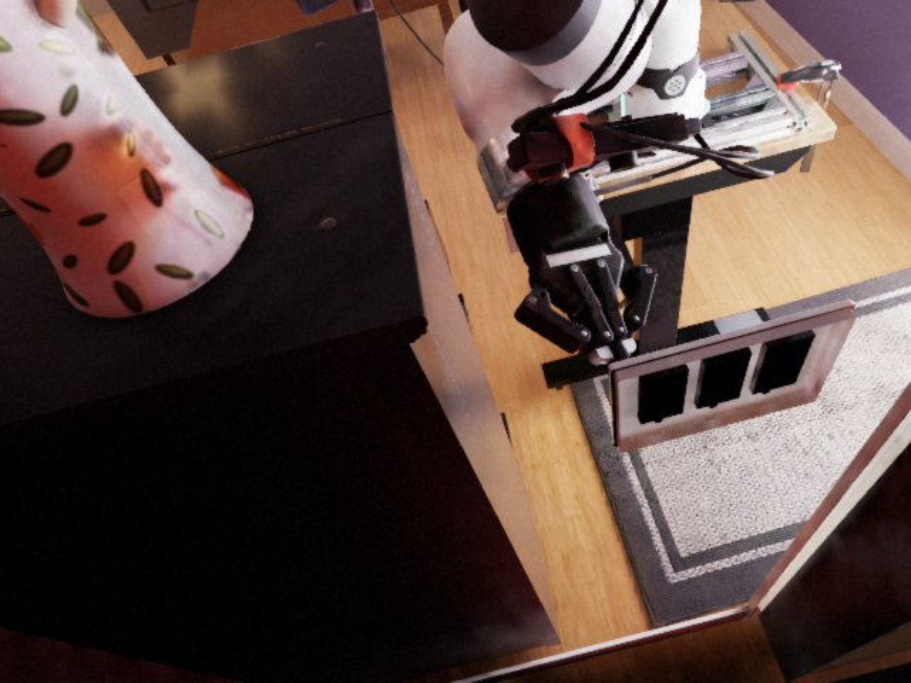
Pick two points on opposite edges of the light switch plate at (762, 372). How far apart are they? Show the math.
Physical size ≈ 17.5 cm
Edge pixels: (610, 410), (842, 347)
Size in the image = √((842 − 610)² + (410 − 347)²) = 240 px
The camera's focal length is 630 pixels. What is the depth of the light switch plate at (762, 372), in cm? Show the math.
Distance from the camera = focal length × physical size / size in the image = 630 × 17.5 / 240 = 45.9 cm
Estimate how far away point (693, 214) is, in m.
2.122
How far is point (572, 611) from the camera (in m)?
1.489
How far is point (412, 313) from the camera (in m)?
0.389
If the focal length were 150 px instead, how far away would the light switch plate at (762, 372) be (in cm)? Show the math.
Distance from the camera = focal length × physical size / size in the image = 150 × 17.5 / 240 = 10.9 cm
